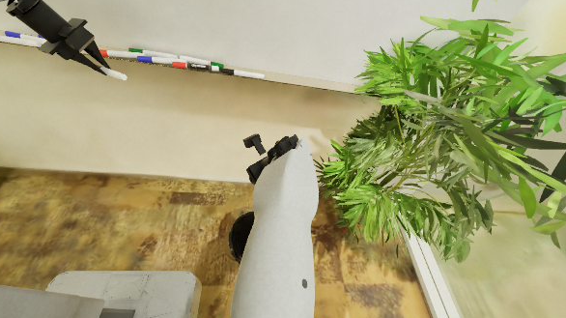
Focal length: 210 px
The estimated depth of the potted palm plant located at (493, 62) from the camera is 477 mm.
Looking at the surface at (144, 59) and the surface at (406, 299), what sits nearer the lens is the surface at (144, 59).
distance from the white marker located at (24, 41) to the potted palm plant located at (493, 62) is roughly 1198 mm
